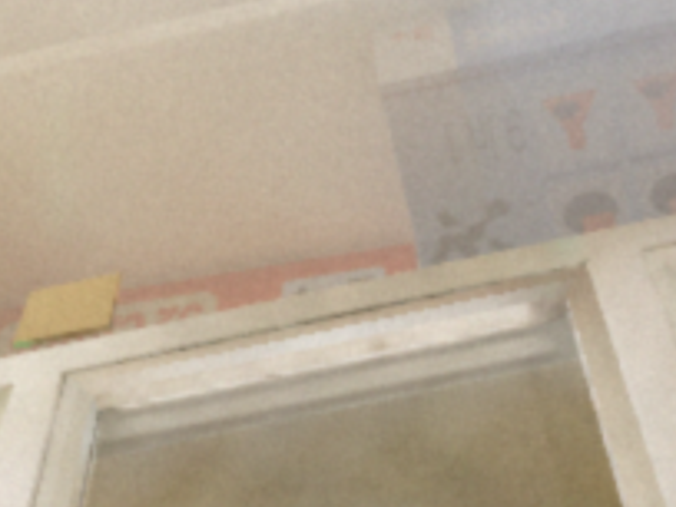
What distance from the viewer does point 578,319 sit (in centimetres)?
37.3

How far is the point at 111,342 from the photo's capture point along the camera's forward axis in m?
0.405

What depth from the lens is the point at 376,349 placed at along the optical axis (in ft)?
1.282

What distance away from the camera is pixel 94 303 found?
17.34 inches

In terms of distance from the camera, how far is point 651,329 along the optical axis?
0.356 meters

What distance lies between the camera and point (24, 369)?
1.325 feet

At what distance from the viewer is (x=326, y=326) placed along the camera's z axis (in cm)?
39.3
